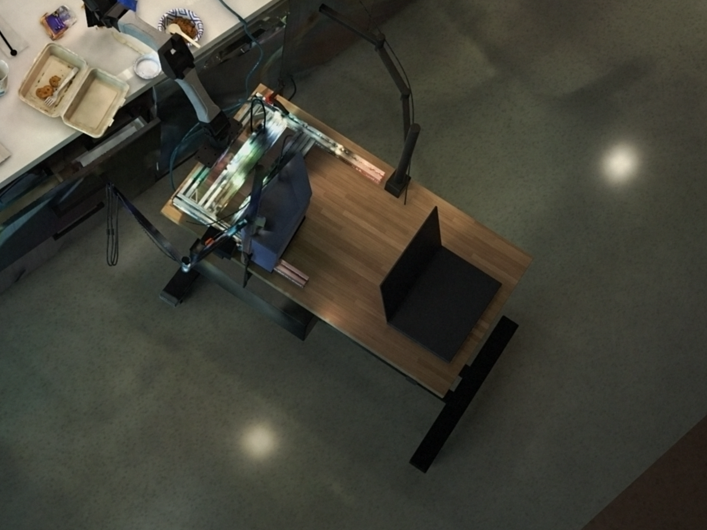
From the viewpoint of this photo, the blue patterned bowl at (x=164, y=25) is 4.9 metres away.
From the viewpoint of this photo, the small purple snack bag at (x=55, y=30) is 4.8 metres away.
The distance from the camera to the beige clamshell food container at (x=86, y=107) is 4.8 metres.
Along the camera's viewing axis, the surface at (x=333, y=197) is 4.9 metres out.
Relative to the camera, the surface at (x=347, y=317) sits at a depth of 4.7 metres.
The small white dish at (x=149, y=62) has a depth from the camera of 4.9 metres.
